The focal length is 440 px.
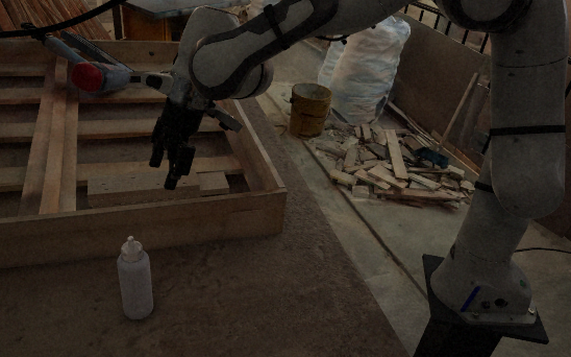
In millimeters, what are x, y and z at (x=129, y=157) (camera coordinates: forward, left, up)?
(1299, 459, 62)

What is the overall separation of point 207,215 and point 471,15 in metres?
0.661

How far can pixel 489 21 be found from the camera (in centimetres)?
59.6

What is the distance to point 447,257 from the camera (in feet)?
3.076

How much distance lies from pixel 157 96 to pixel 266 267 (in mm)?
853

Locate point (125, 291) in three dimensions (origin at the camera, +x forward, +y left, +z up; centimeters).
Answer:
(79.8, 29.1, -20.6)

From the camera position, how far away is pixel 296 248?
1.065 metres

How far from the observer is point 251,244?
1056 millimetres

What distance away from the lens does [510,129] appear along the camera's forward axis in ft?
2.324

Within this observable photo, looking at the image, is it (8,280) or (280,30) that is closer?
(280,30)

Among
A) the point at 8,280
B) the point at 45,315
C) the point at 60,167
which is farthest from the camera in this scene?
the point at 60,167

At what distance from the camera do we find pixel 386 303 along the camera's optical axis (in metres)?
2.172

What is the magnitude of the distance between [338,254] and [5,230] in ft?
2.313

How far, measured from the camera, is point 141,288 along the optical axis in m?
0.798

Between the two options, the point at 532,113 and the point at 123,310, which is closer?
the point at 532,113

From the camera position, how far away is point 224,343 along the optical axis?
82.2 cm

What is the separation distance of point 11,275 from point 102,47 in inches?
42.85
